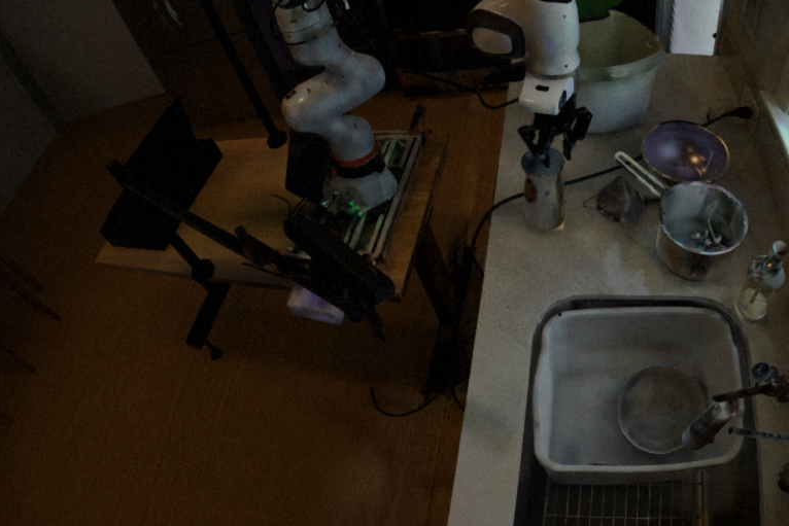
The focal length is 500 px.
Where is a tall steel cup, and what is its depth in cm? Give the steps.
Position in the image: (546, 200)
Endpoints: (524, 190), (564, 188)
Apparent size = √((564 − 524)² + (190 − 188)²) = 40 px
Physical size ≈ 7.6 cm
Depth = focal length × physical size ÷ apparent size = 500 × 7.6 ÷ 40 = 95.0 cm
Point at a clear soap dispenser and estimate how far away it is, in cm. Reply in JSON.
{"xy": [749, 297], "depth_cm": 77.3}
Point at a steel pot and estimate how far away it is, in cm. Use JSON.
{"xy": [715, 202], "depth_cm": 89.3}
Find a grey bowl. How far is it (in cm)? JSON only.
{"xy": [644, 400], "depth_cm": 97.6}
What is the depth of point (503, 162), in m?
1.147
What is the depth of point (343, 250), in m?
0.587
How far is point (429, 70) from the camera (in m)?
2.679
